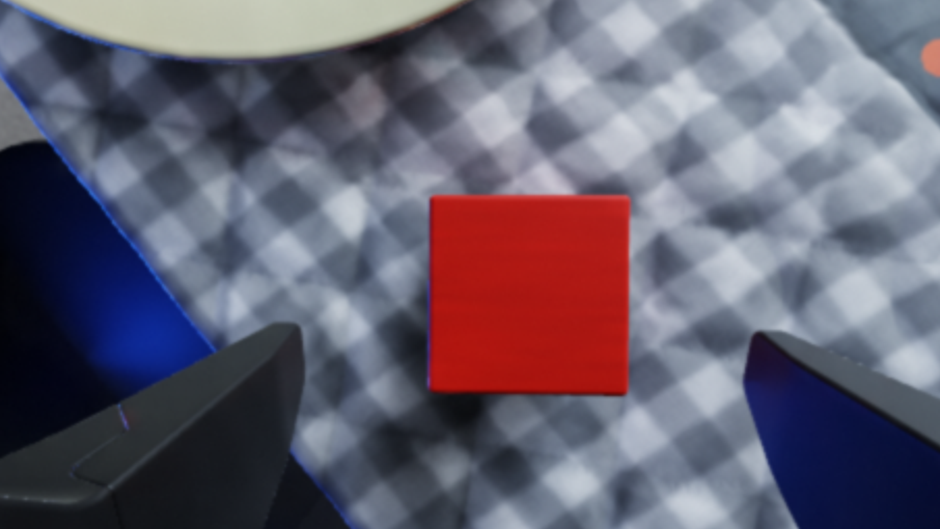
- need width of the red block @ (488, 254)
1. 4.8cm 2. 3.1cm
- 2
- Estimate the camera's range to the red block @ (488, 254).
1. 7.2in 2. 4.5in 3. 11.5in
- 2
